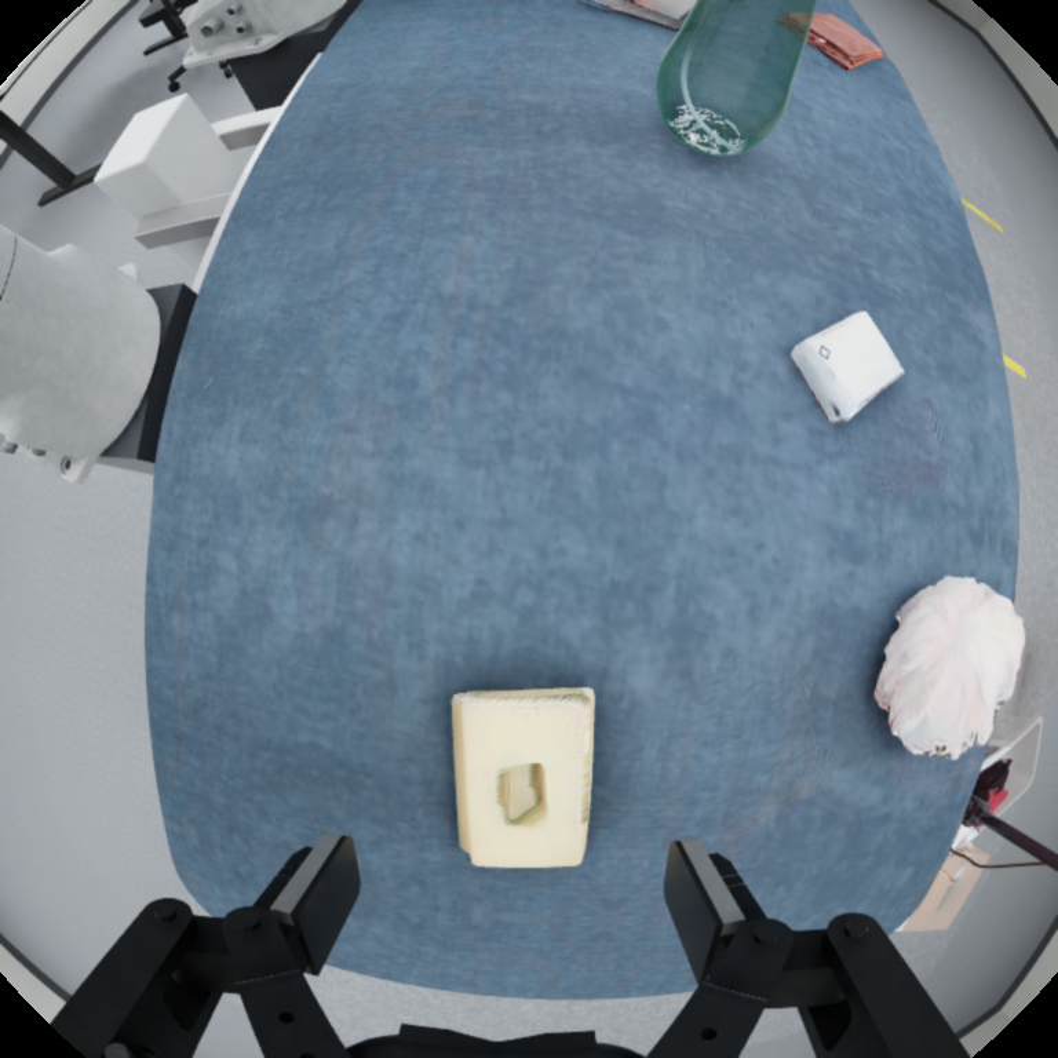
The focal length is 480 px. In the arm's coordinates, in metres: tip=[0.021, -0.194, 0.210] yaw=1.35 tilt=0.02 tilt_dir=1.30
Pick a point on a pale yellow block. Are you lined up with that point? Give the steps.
Pale yellow block: at (509, 736)
Going straight down, the gripper lands at: (515, 720)
Gap right in the image ~ -0.003 m
Gap up in the image ~ -0.009 m
Image right, in the arm's axes = (cos(yaw), sin(yaw)) = (cos(1.35), sin(1.35)) = (0.219, 0.976)
Image up, in the arm's axes = (-sin(yaw), cos(yaw)) = (-0.976, 0.219)
Move = gap right * image right + gap up * image up = -0.003 * (0.219, 0.976) + (-0.009) * (-0.976, 0.219) = (0.008, -0.005) m
Target = tip + move = (0.021, -0.194) + (0.008, -0.005) = (0.029, -0.199) m
Distance to move = sqrt(0.008**2 + (-0.005)**2) = 0.009 m
Lined up (within 0.02 m)? 0.009 < 0.02, so yes
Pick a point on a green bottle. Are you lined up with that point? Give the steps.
Green bottle: at (751, 51)
Going straight down, the gripper lands at: (515, 720)
Gap right in the image ~ 0.136 m
Gap up in the image ~ 0.379 m
Image right, in the arm's axes = (cos(yaw), sin(yaw)) = (cos(1.35), sin(1.35)) = (0.219, 0.976)
Image up, in the arm's axes = (-sin(yaw), cos(yaw)) = (-0.976, 0.219)
Move = gap right * image right + gap up * image up = 0.136 * (0.219, 0.976) + 0.379 * (-0.976, 0.219) = (-0.340, 0.216) m
Target = tip + move = (0.021, -0.194) + (-0.340, 0.216) = (-0.319, 0.022) m
Distance to move = sqrt((-0.340)**2 + 0.216**2) = 0.403 m
Lined up (within 0.02 m)? 0.403 >= 0.02, so no
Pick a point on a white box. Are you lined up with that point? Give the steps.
White box: at (847, 385)
Going straight down, the gripper lands at: (515, 720)
Gap right in the image ~ 0.207 m
Gap up in the image ~ 0.189 m
Image right, in the arm's axes = (cos(yaw), sin(yaw)) = (cos(1.35), sin(1.35)) = (0.219, 0.976)
Image up, in the arm's axes = (-sin(yaw), cos(yaw)) = (-0.976, 0.219)
Move = gap right * image right + gap up * image up = 0.207 * (0.219, 0.976) + 0.189 * (-0.976, 0.219) = (-0.139, 0.243) m
Target = tip + move = (0.021, -0.194) + (-0.139, 0.243) = (-0.118, 0.049) m
Distance to move = sqrt((-0.139)**2 + 0.243**2) = 0.280 m
Lined up (within 0.02 m)? 0.280 >= 0.02, so no
